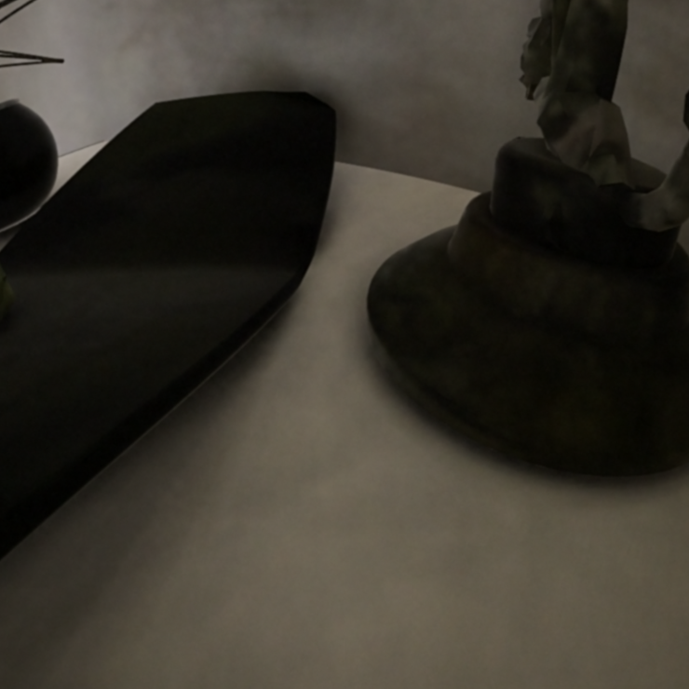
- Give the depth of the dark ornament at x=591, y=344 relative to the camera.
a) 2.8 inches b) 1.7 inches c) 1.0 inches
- a) 2.8 inches
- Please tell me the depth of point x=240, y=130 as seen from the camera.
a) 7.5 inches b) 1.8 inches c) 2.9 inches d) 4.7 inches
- a) 7.5 inches
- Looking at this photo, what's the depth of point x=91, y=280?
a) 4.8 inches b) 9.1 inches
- a) 4.8 inches
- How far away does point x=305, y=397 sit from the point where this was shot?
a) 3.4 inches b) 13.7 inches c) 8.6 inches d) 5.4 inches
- a) 3.4 inches
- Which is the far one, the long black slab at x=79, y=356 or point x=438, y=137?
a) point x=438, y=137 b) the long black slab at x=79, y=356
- a) point x=438, y=137
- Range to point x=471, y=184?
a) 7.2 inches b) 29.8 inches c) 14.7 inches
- a) 7.2 inches
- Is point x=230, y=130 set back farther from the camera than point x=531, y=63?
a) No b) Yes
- b) Yes
